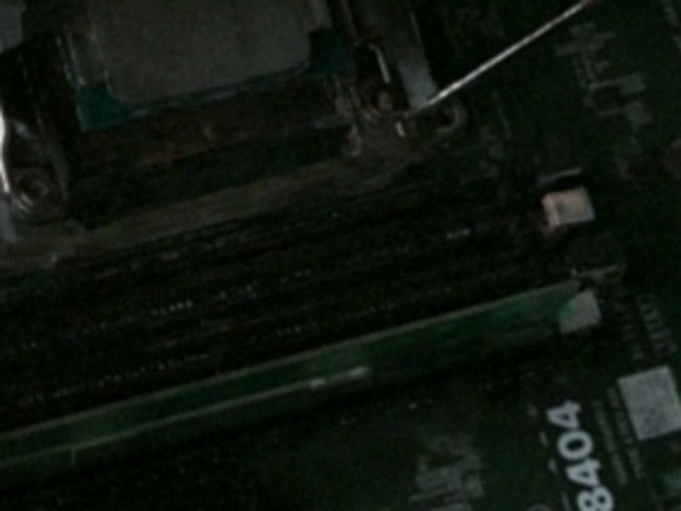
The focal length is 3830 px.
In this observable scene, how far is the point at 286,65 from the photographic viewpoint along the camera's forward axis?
2.376 ft

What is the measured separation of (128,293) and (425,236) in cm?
6.0

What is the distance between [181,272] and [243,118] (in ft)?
0.115

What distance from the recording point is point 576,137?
0.734 metres

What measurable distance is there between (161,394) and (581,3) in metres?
0.107

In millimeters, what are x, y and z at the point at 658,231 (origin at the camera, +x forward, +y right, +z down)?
(748, 62, -5)

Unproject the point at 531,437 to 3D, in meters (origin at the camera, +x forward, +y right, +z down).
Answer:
(0.732, 0.036, 0.035)

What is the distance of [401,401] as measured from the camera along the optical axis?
73.1 centimetres

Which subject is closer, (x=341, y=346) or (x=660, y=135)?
(x=341, y=346)

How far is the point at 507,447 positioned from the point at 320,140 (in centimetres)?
7.1

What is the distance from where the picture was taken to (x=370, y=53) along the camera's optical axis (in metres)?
0.751

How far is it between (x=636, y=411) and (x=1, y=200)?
0.129 m

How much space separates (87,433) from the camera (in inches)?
27.53

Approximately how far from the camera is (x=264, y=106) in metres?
0.748

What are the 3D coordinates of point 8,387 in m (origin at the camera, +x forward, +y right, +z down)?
(0.721, -0.062, 0.025)

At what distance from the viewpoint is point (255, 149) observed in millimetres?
743

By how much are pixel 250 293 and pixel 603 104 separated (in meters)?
0.082

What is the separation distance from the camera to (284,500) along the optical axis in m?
0.724

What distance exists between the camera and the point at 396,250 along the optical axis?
0.743m
